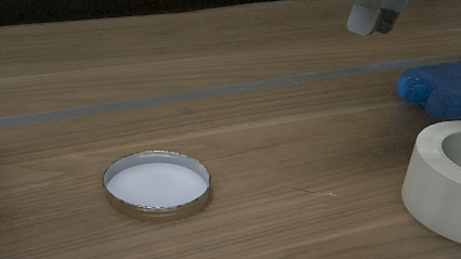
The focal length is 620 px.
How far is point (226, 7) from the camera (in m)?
0.891
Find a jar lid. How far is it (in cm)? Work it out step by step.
Location: (154, 193)
Edges: (103, 185), (209, 185)
Size in pixels = 209 - 103 = 106 px
True size ≈ 8.7 cm
Distance = focal length · true size / size in pixels = 620 · 8.7 / 106 = 50.9 cm
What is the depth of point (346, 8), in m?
0.921
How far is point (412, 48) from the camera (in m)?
0.806
